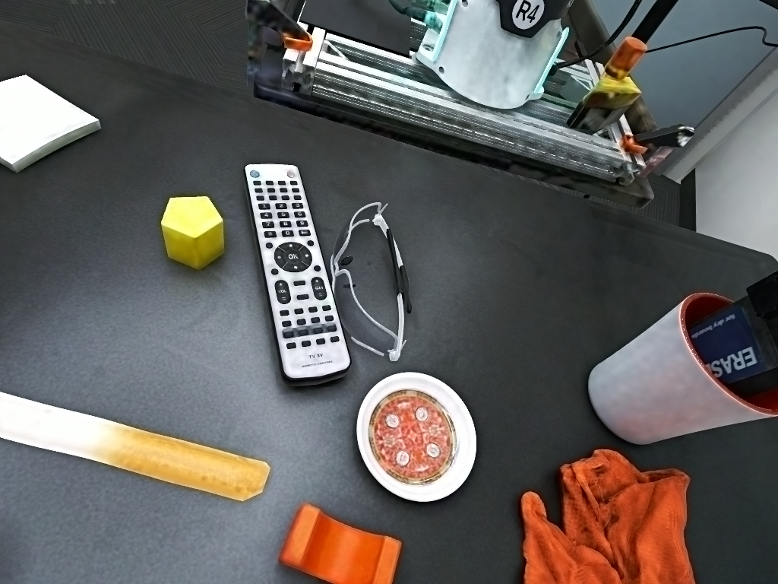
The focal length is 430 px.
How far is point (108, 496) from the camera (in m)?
0.240
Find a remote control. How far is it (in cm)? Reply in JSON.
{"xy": [303, 312], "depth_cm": 31.1}
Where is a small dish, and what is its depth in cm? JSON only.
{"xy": [412, 453], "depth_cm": 29.6}
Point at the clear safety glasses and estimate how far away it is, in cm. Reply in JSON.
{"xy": [386, 338], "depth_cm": 31.4}
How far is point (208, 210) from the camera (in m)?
0.315
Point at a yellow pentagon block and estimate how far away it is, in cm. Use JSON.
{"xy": [194, 235], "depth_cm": 30.0}
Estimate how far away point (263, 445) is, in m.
0.277
